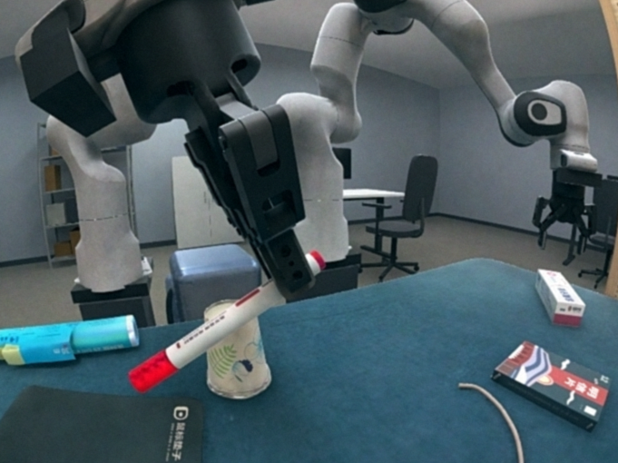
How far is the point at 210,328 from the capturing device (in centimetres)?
15.8

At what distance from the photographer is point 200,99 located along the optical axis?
0.370ft

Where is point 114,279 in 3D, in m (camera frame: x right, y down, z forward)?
(-0.376, 0.090, 0.483)

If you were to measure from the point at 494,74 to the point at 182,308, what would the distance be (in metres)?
0.856

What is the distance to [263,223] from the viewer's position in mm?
126

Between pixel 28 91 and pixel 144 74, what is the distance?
0.181ft

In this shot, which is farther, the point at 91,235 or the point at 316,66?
the point at 316,66

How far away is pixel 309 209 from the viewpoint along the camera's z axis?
675 mm

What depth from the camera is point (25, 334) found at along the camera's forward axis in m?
0.251

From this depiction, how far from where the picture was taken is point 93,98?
11.2cm

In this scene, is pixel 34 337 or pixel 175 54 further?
pixel 34 337

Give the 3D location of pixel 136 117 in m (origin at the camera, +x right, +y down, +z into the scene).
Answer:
(-0.313, -0.211, 0.451)

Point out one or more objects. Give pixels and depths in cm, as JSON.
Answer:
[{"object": "blue cylinder", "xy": [123, 330], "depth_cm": 32.3}, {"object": "white paper cup", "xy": [240, 341], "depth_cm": 26.4}]

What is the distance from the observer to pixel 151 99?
0.377ft

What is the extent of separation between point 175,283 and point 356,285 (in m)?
0.430

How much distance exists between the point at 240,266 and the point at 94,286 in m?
0.320

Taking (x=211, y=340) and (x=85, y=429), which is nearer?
(x=211, y=340)

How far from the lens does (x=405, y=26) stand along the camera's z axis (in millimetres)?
551
